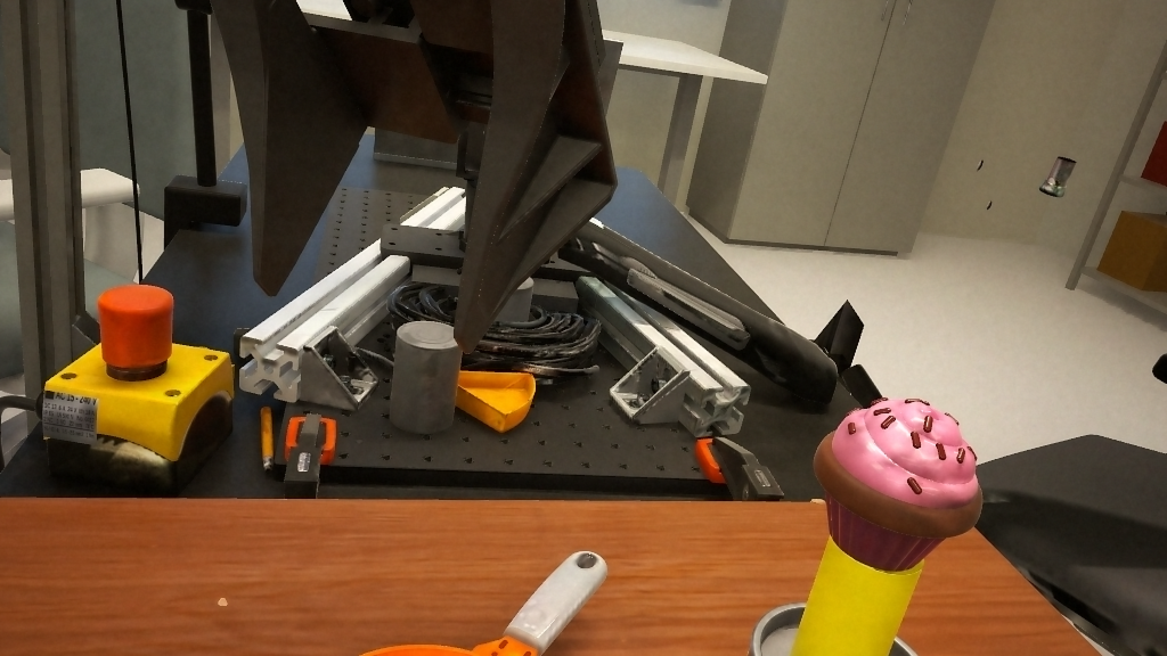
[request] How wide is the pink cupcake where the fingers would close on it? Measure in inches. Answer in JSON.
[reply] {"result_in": 1.9}
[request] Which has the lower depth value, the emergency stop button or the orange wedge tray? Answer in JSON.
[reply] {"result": "emergency stop button"}
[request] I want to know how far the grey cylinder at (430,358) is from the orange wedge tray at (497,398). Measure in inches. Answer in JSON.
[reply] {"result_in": 3.3}
